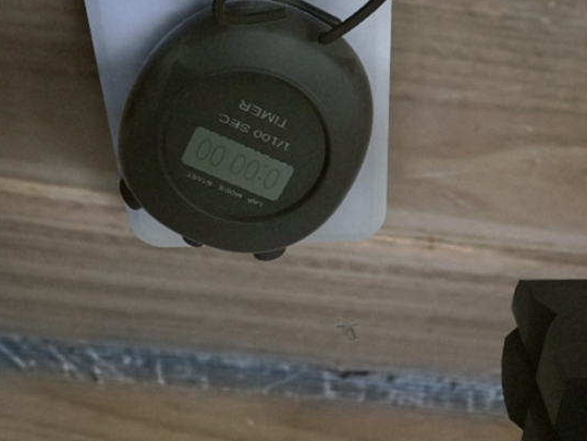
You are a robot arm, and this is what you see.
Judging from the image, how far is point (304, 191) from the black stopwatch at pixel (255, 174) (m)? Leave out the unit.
0.014

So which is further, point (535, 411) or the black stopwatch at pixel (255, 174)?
black stopwatch at pixel (255, 174)

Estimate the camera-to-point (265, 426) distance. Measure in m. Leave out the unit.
0.318

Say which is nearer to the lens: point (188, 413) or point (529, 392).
point (529, 392)

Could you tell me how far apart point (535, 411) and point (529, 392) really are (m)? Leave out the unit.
0.004

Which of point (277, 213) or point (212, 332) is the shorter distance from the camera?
point (277, 213)

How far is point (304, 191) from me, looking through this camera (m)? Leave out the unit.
0.199

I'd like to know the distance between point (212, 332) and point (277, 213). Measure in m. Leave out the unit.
0.101

